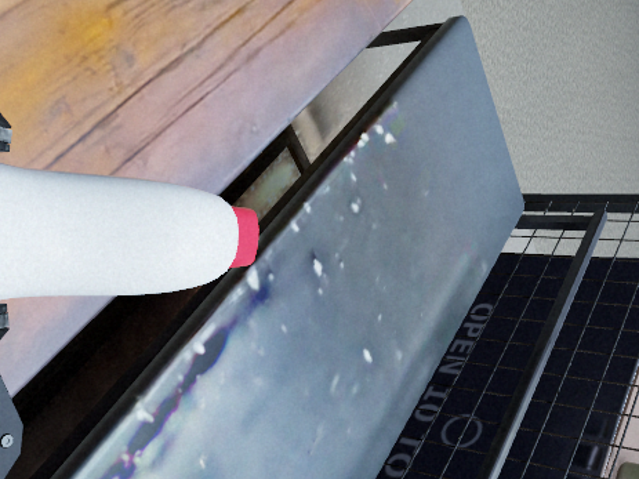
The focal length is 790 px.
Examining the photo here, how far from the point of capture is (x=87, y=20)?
17.40 inches

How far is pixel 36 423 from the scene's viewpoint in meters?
1.240

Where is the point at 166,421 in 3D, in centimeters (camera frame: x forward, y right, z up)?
(80.3, -15.2, -18.1)

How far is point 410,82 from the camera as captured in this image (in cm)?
114.8

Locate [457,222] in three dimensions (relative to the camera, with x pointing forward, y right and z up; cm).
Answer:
(125.7, 22.0, 2.7)

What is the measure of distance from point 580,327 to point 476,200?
0.897 feet

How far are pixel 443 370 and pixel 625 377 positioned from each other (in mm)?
306

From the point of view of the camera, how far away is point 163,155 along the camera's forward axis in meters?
0.488

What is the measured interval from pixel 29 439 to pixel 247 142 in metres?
0.873

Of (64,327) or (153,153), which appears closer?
(64,327)

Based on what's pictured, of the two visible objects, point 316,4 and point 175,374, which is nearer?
point 316,4

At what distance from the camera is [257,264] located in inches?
35.80

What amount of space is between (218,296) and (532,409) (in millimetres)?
588

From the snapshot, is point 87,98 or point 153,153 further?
point 153,153

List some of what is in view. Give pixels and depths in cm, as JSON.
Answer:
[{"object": "blue-grey bench", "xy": [340, 264], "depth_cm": 101.8}, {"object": "black wire mesh fence", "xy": [587, 202], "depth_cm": 151.7}]

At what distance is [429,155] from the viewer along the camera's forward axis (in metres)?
1.183

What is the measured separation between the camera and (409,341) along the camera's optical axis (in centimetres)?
115.5

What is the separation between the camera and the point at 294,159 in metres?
1.678
